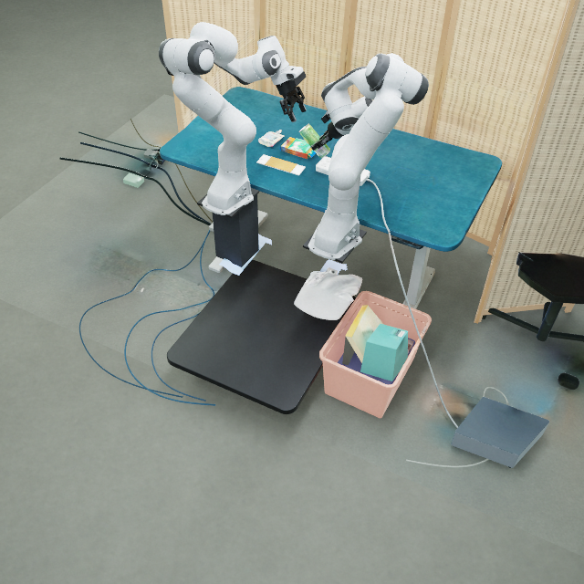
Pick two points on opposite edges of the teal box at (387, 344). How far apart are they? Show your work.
Real size ≈ 23.3 cm
Edges: (378, 377), (393, 326)
Apparent size = √((393 − 378)² + (377 − 326)²) = 53 px
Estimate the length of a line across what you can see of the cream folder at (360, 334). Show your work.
Real size ≈ 26.2 cm
Edges: (345, 364), (373, 312)
Apparent size = √((373 − 345)² + (364 − 312)²) = 59 px
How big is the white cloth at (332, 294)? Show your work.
Real size ≈ 22.3 cm
Edges: (305, 281), (350, 303)
Apparent size = √((350 − 305)² + (303 − 281)²) = 50 px
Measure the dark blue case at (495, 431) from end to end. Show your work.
Real size ≈ 28.5 cm
Edges: (464, 419), (532, 445)
Apparent size = √((532 − 464)² + (445 − 419)²) = 73 px
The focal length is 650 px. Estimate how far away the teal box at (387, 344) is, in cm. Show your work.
Distance = focal length × real size ÷ apparent size = 650 × 23.3 ÷ 53 = 285.8 cm
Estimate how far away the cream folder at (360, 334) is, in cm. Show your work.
Distance = focal length × real size ÷ apparent size = 650 × 26.2 ÷ 59 = 288.6 cm
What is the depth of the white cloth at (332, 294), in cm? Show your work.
Distance = focal length × real size ÷ apparent size = 650 × 22.3 ÷ 50 = 289.9 cm
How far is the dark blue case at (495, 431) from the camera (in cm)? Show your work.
Distance = focal length × real size ÷ apparent size = 650 × 28.5 ÷ 73 = 253.8 cm
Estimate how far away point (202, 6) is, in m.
3.380
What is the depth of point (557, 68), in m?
2.331
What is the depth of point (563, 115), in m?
2.459
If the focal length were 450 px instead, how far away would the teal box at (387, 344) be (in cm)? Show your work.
Distance = focal length × real size ÷ apparent size = 450 × 23.3 ÷ 53 = 197.8 cm
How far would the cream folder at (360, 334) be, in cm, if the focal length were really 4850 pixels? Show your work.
Distance = focal length × real size ÷ apparent size = 4850 × 26.2 ÷ 59 = 2153.7 cm
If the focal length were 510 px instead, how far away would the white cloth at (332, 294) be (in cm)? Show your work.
Distance = focal length × real size ÷ apparent size = 510 × 22.3 ÷ 50 = 227.5 cm
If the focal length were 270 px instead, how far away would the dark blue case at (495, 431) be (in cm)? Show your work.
Distance = focal length × real size ÷ apparent size = 270 × 28.5 ÷ 73 = 105.4 cm
